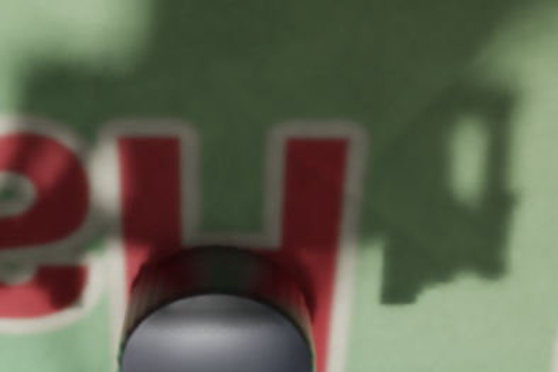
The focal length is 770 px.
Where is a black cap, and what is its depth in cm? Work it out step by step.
Position in the image: (180, 354)
Edge pixels: (118, 345), (314, 345)
Span in pixels = 314 - 118 = 196 px
Actual span ≈ 3.8 cm
Depth = focal length * actual span / span in pixels = 770 * 3.8 / 196 = 14.9 cm
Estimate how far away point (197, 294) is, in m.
0.145
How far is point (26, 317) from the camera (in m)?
0.168
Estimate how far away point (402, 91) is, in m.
0.144
